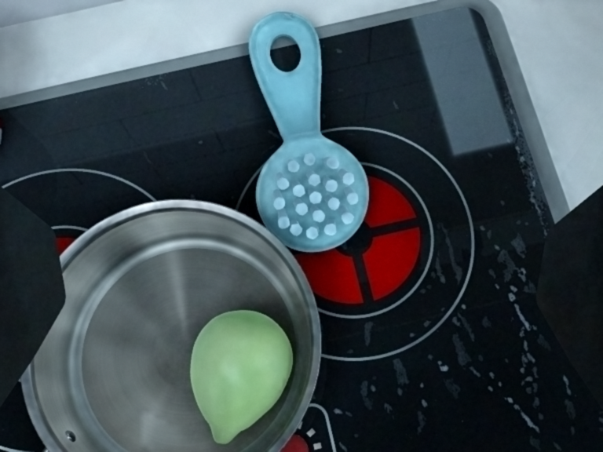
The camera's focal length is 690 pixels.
distance camera the light blue utensil seen at (292, 202)

25.2 centimeters

distance camera the green fruit seen at (237, 344)

21.9 centimeters

distance camera the surface at (492, 140)

26.9 centimeters

